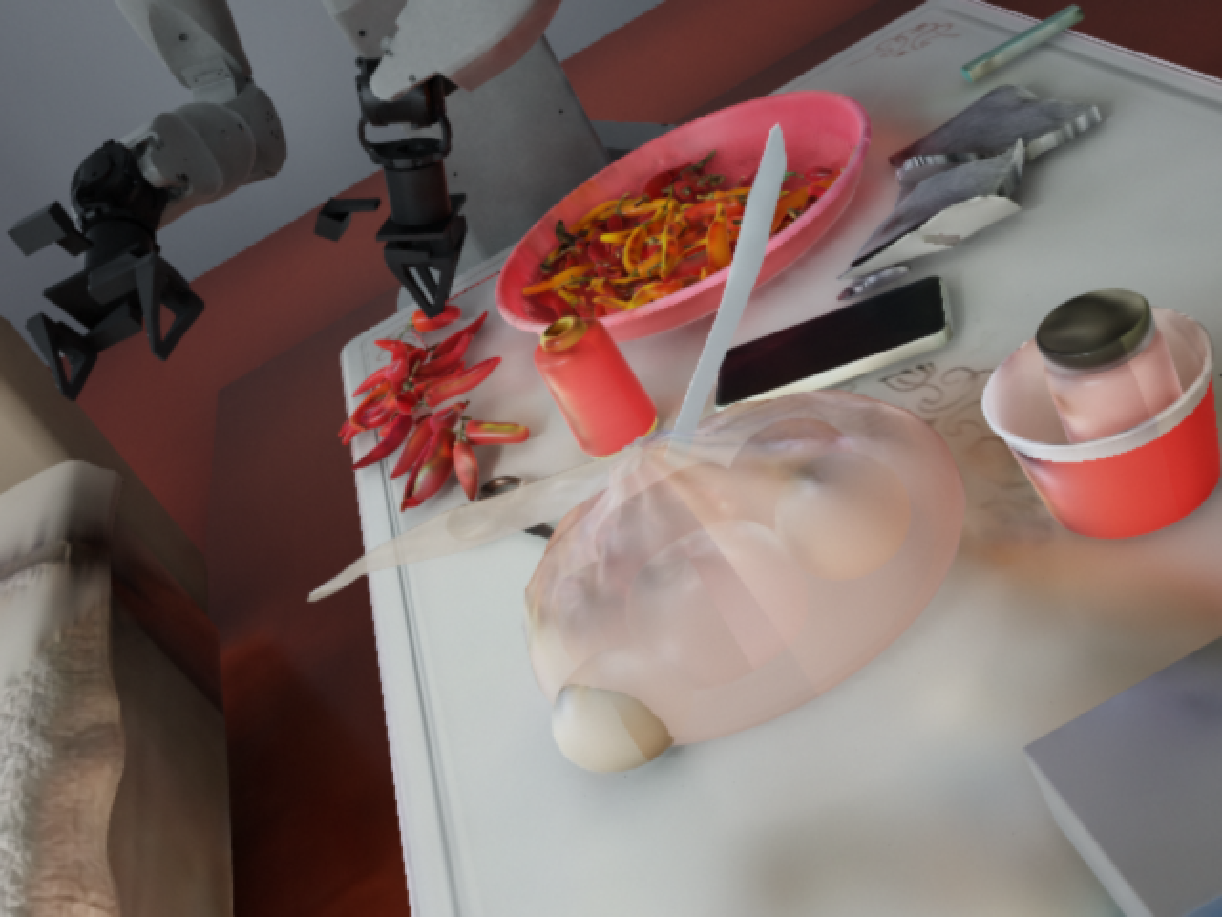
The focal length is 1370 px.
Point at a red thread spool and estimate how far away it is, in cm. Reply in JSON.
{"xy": [592, 400], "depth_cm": 97.4}
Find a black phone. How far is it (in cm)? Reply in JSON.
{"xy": [820, 365], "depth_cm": 94.7}
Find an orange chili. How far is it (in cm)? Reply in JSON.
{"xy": [718, 255], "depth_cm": 108.6}
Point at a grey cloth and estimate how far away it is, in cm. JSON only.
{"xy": [995, 148], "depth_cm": 107.1}
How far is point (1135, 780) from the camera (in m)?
0.52
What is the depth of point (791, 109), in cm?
128.1
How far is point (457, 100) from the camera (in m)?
1.49
